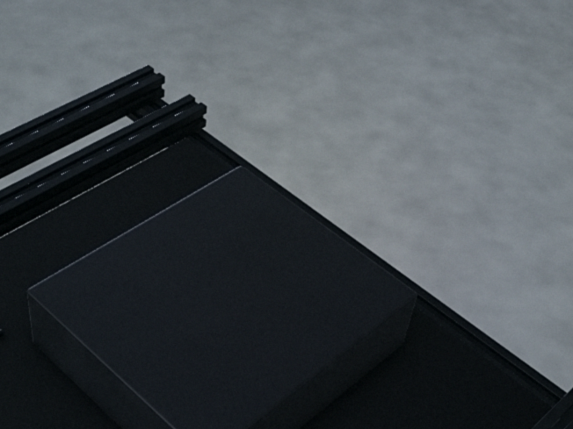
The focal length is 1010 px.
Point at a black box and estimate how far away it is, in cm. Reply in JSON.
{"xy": [184, 311], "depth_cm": 86.5}
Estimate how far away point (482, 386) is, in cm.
92.7
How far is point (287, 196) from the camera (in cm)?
109.3
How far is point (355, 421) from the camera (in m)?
0.89
